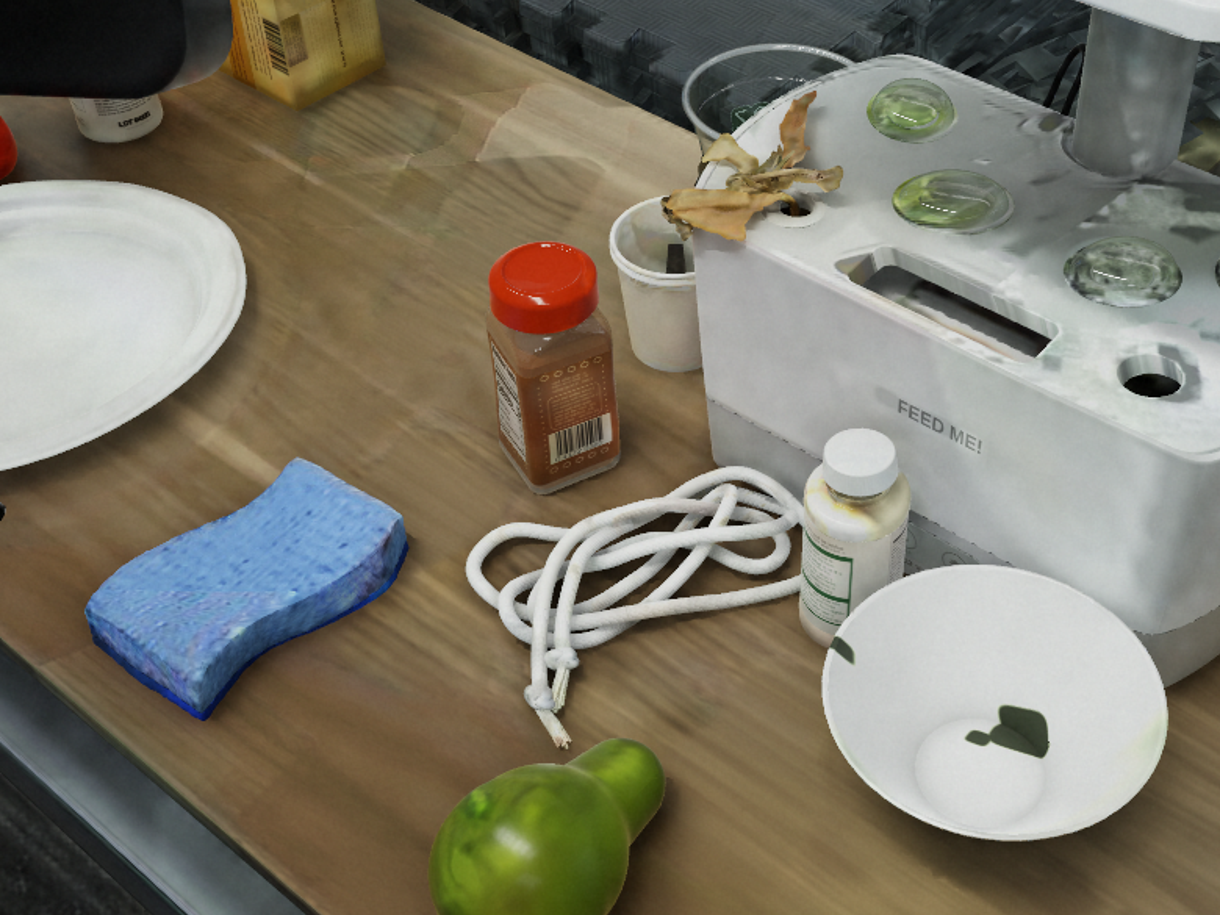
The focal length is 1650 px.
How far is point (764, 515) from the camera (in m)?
0.711
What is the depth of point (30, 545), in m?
0.695
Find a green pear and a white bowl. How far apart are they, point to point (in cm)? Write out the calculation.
Green pear: pixel (570, 839), depth ≈ 53.0 cm
White bowl: pixel (1073, 721), depth ≈ 61.7 cm
Gap across the image ≈ 17.7 cm
Depth gap = 61.7 − 53.0 = 8.7 cm
Straight-line distance = √(gap across the image² + depth gap²) = √(17.7² + 8.7²) = 19.7 cm
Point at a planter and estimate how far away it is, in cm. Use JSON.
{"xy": [1006, 141], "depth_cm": 68.7}
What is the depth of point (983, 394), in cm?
59.3
